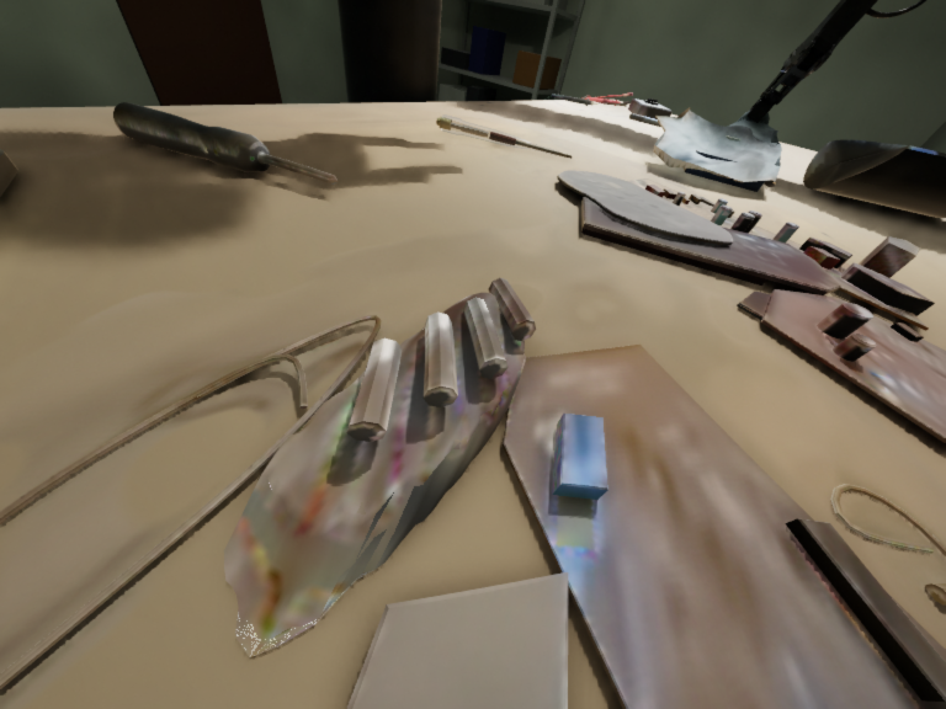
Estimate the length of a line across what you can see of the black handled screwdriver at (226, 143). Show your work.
True size ~ 1.9 cm
Edges: (221, 164), (230, 129)
Size in pixels = sqrt((230 - 221)**2 + (164 - 129)**2) = 36 px
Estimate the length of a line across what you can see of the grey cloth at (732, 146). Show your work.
True size ~ 14.3 cm
Edges: (658, 141), (782, 150)
Size in pixels = sqrt((782 - 658)**2 + (150 - 141)**2) = 124 px
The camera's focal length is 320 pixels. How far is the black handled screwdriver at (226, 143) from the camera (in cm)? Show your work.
Distance from the camera = focal length * true size / size in pixels = 320 * 1.9 / 36 = 16.9 cm
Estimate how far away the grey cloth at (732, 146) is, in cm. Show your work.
Distance from the camera = focal length * true size / size in pixels = 320 * 14.3 / 124 = 36.9 cm
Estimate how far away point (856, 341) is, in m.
0.128
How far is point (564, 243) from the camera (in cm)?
18.1
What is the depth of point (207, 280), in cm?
11.3
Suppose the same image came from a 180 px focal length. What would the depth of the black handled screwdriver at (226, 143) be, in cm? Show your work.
Distance from the camera = focal length * true size / size in pixels = 180 * 1.9 / 36 = 9.5 cm
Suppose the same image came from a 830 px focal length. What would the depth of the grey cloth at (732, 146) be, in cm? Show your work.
Distance from the camera = focal length * true size / size in pixels = 830 * 14.3 / 124 = 95.7 cm
